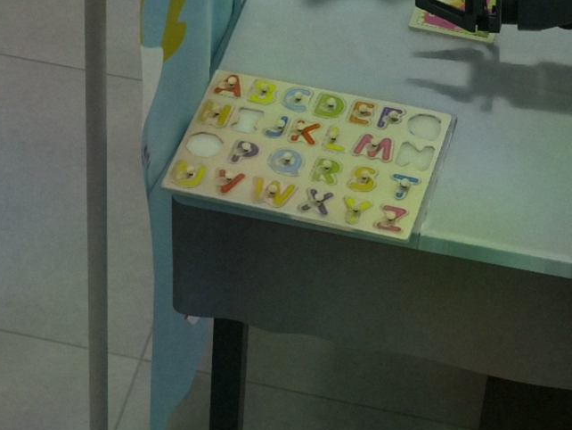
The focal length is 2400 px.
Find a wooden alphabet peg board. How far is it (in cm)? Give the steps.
Location: (420, 155)
Edges: (188, 126), (431, 179)
Apparent size = sqrt((431 - 188)**2 + (179 - 126)**2) = 249 px
Physical size ~ 29.1 cm
Depth = focal length * physical size / apparent size = 2400 * 29.1 / 249 = 280.5 cm
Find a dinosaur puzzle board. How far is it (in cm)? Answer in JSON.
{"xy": [413, 23], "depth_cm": 296.2}
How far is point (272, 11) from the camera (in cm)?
298.6
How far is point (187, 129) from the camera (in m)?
2.82
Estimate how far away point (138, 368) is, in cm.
355.5
